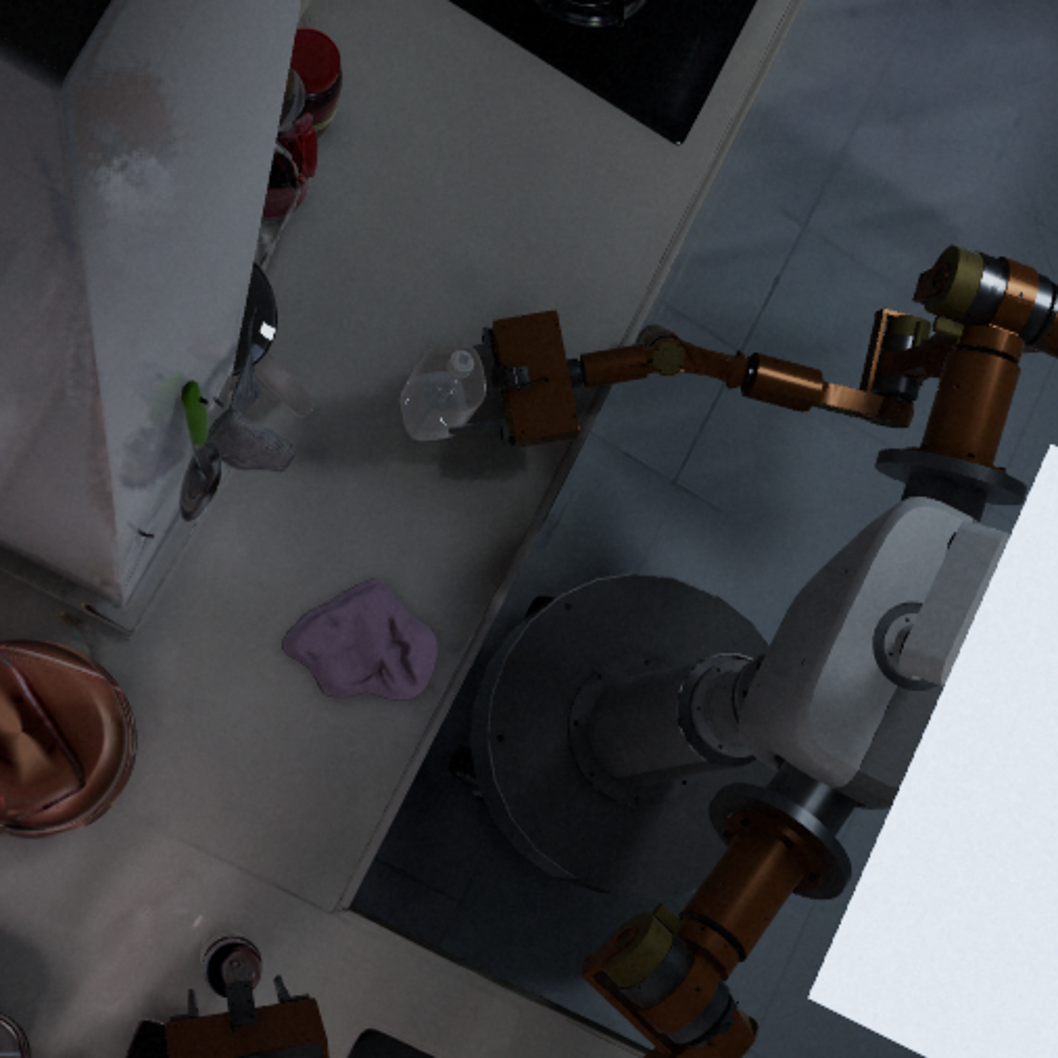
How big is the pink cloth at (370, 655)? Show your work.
Real size ~ 16.7 cm
Edges: (320, 605), (412, 697)
Size in pixels = sqrt((412 - 320)**2 + (697 - 605)**2) = 130 px
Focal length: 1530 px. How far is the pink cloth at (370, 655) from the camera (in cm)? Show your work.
Depth = focal length * real size / size in pixels = 1530 * 16.7 / 130 = 196.5 cm
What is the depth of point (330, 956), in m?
1.948
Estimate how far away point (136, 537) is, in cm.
158.1
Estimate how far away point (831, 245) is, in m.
3.067
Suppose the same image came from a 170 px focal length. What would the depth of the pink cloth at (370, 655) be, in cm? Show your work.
Depth = focal length * real size / size in pixels = 170 * 16.7 / 130 = 21.8 cm
